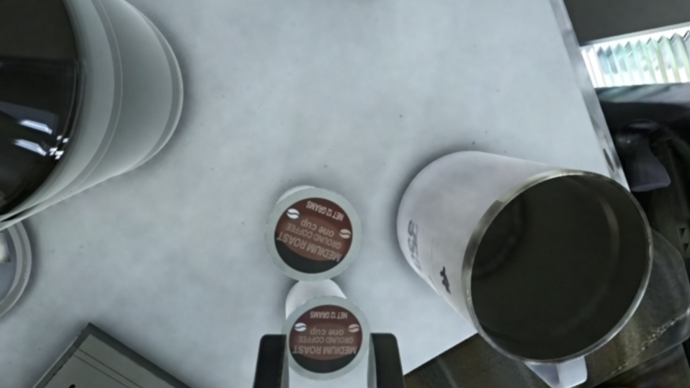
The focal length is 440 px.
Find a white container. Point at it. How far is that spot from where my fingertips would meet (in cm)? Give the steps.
Where the fingertips would meet: pixel (329, 358), depth ≈ 12.9 cm
White container: pixel (527, 229), depth ≈ 28.0 cm
Ahead = object depth − fingertip depth = 28.0 − 12.9 = 15.1 cm
Right of the fingertips ≈ 12.7 cm
Down from the fingertips ≈ -2.8 cm
Distance = √(ahead² + right² + down²) = √(15.1² + 12.7² + (-2.8)²) = 19.9 cm
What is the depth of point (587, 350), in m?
0.202
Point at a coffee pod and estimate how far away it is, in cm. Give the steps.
Pixel: (312, 242)
Edges: (291, 277), (334, 192)
Apparent span = √((334 − 291)² + (277 − 192)²) = 95 px
True span ≈ 4.9 cm
Depth = focal length × true span / apparent span = 440 × 4.9 / 95 = 22.7 cm
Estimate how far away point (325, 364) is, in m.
0.240
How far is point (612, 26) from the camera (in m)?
0.723
